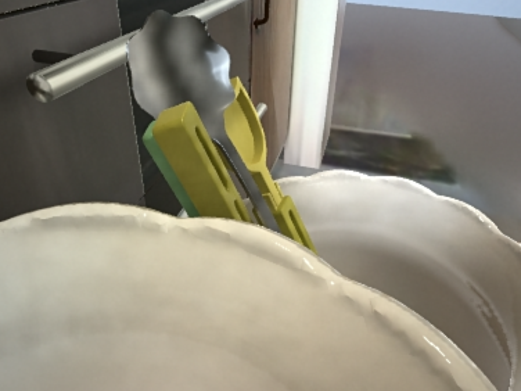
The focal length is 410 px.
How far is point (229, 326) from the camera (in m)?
0.053
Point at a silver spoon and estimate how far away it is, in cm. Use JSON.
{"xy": [184, 61], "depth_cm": 8.9}
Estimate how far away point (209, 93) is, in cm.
9.2
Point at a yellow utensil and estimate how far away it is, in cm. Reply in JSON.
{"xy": [182, 135], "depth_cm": 7.0}
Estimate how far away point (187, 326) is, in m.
0.055
